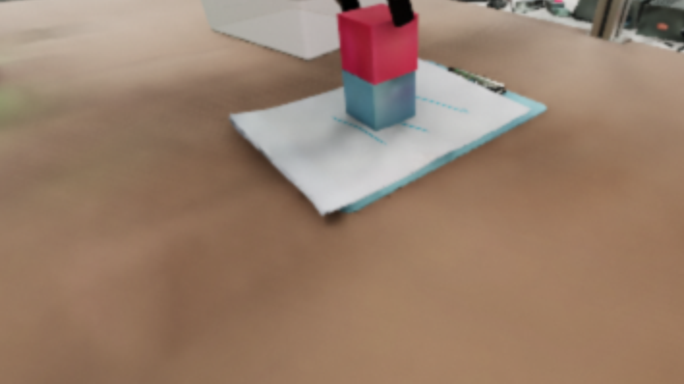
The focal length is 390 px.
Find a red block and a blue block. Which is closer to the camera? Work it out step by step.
Red block: at (391, 51), depth ~ 40.5 cm
Blue block: at (400, 101), depth ~ 44.9 cm
Compare the depths: 40.5 < 44.9
Answer: red block
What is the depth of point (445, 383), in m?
0.223
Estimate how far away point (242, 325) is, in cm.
25.5
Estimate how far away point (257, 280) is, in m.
0.284
